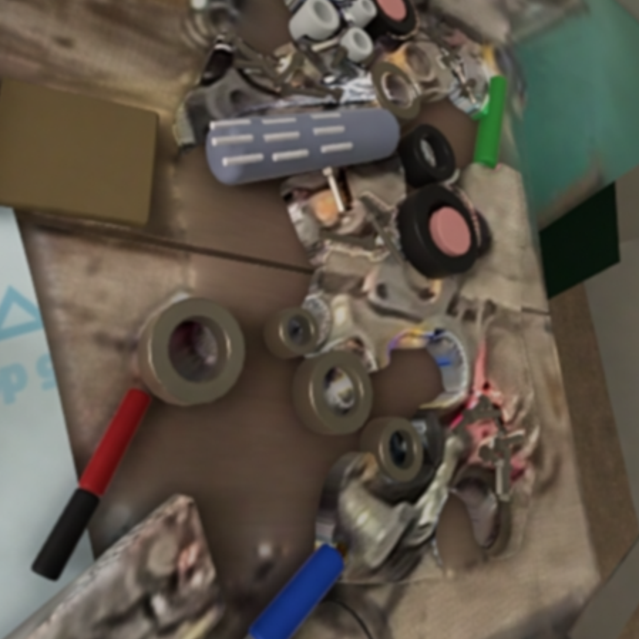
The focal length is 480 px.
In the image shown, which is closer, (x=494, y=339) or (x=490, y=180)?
(x=494, y=339)

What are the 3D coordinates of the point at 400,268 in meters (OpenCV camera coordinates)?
(0.044, -0.031, 0.265)

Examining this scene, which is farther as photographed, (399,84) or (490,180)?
(490,180)

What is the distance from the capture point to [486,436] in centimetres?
26.4

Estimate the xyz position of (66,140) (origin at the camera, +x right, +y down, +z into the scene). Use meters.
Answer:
(-0.091, -0.065, 0.159)

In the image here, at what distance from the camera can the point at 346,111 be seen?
0.761 ft

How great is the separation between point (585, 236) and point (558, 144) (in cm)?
62.3

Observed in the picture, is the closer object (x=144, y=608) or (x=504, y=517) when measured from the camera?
(x=144, y=608)

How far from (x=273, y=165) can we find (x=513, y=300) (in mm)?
188

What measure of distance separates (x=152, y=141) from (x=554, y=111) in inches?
22.78

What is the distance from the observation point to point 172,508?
0.16 meters

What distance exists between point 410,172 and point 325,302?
0.11 meters

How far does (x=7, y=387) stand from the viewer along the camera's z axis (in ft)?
0.48

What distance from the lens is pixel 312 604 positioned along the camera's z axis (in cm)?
18.7

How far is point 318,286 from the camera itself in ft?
0.73

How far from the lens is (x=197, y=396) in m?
0.17

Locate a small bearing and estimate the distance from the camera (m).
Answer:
(399, 440), 0.232 m

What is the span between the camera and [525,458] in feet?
0.93
